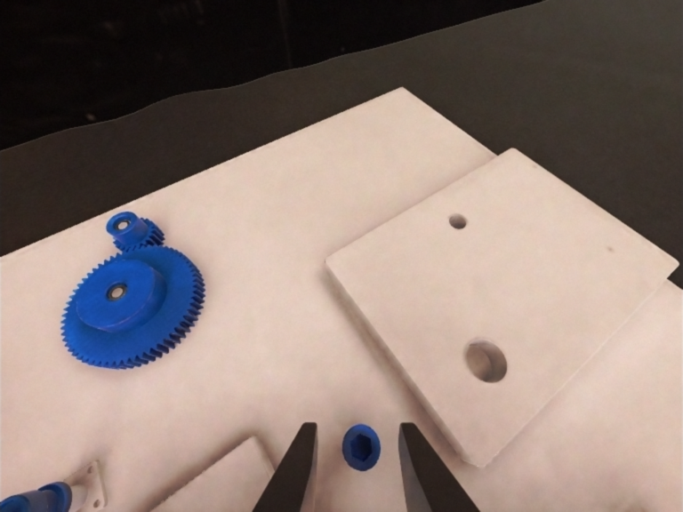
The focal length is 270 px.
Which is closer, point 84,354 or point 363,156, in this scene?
point 84,354

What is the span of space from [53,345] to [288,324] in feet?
0.373

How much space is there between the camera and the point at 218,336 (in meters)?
0.135

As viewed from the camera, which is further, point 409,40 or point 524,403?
point 409,40

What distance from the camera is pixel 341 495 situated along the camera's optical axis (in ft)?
0.347

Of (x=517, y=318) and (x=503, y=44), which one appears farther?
(x=503, y=44)

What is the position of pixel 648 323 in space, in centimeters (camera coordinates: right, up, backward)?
(15.6, -3.4, -13.8)

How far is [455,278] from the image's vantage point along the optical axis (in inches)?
5.34

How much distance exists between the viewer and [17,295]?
0.477 ft

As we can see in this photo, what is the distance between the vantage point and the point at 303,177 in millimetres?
187

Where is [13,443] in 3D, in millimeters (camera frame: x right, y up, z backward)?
(-137, -78, -114)

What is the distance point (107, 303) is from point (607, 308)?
0.230 meters

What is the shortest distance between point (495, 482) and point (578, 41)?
0.416m

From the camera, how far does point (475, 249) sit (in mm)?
144

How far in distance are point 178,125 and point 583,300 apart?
0.949 ft

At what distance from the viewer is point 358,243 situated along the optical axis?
0.478 feet

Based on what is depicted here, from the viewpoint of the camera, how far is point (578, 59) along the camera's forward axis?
10.82 inches
